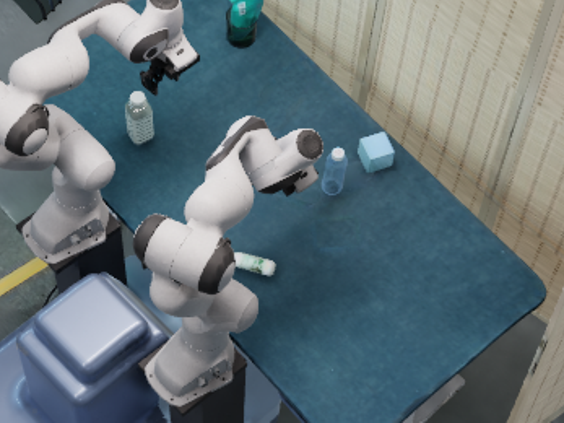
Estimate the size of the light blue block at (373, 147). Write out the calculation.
Actual span: about 9.2 cm
Endpoints: (368, 136), (383, 167)
Apparent span = sqrt((383 - 368)^2 + (167 - 136)^2) = 34 px
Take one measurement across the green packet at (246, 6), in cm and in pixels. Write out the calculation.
Actual span: about 8.9 cm
Endpoints: (232, 8), (263, 4)
Apparent span = sqrt((263 - 232)^2 + (8 - 4)^2) = 31 px
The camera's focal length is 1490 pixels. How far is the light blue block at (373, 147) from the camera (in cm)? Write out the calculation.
Distance from the camera = focal length * actual span / apparent span = 1490 * 9.2 / 34 = 403.2 cm
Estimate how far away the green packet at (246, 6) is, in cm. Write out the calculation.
Distance from the camera = focal length * actual span / apparent span = 1490 * 8.9 / 31 = 427.8 cm
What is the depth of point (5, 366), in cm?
407.2
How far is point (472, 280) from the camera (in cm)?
381.5
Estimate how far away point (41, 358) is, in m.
3.670
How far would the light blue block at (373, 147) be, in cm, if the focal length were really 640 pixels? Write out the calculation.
Distance from the camera = focal length * actual span / apparent span = 640 * 9.2 / 34 = 173.2 cm
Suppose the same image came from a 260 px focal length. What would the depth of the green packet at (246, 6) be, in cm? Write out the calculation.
Distance from the camera = focal length * actual span / apparent span = 260 * 8.9 / 31 = 74.6 cm
